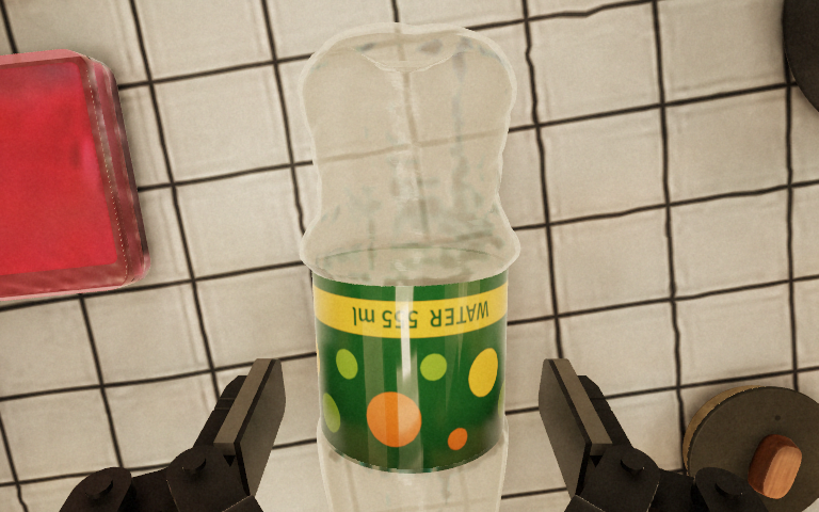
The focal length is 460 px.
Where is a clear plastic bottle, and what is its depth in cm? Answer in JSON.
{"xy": [437, 105], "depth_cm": 10.9}
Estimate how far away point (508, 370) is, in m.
0.189
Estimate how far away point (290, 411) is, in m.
0.191
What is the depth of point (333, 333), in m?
0.128
